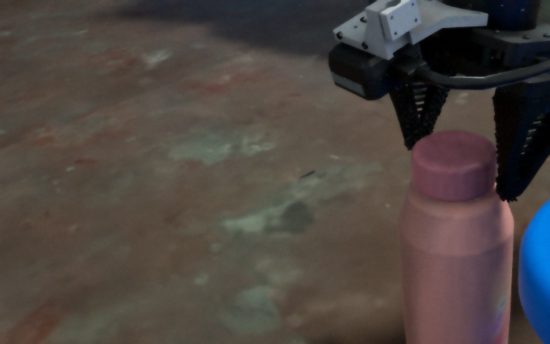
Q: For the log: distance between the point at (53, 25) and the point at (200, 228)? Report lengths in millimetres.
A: 1006
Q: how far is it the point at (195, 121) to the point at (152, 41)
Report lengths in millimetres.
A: 420
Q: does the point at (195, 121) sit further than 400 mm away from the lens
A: yes
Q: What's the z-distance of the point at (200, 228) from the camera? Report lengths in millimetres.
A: 764
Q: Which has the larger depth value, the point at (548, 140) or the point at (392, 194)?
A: point at (392, 194)
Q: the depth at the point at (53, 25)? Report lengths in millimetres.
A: 1572
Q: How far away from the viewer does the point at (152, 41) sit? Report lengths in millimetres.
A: 1359
